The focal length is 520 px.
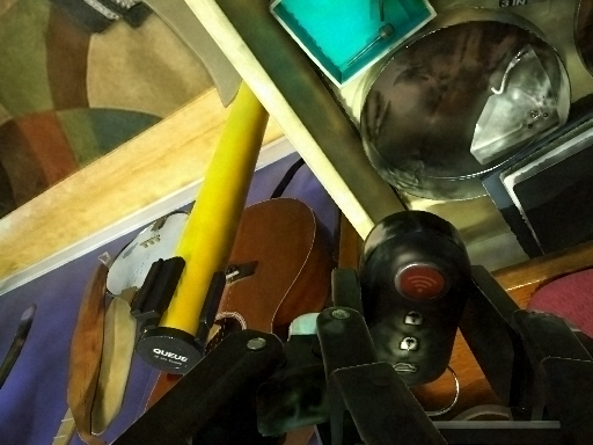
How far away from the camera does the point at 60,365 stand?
54.60 inches

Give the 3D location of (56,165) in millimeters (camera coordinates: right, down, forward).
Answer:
(-790, -189, 1698)

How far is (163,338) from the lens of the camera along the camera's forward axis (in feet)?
1.615

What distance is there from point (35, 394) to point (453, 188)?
1.351m

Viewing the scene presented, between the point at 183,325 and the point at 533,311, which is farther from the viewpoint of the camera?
the point at 183,325

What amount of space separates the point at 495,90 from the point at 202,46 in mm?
1114

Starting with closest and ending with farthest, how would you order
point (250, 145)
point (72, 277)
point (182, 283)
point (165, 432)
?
point (165, 432)
point (182, 283)
point (250, 145)
point (72, 277)

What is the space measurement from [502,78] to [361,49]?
0.092 m

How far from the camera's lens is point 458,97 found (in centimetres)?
34.3

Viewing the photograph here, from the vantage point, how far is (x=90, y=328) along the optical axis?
106.8cm

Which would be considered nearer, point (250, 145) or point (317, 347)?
point (317, 347)

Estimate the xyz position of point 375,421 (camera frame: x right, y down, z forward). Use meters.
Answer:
(0.013, 0.032, 0.082)

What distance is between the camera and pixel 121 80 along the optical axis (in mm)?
1462

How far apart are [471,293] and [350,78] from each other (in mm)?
207

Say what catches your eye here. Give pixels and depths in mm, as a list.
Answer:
- black rectangular slab (527,236): 360 mm
- car key fob (419,275): 141 mm
- yellow stanchion post (175,325): 503 mm

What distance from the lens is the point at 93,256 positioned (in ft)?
5.911

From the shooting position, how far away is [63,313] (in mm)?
1614

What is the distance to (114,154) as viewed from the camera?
1.653m
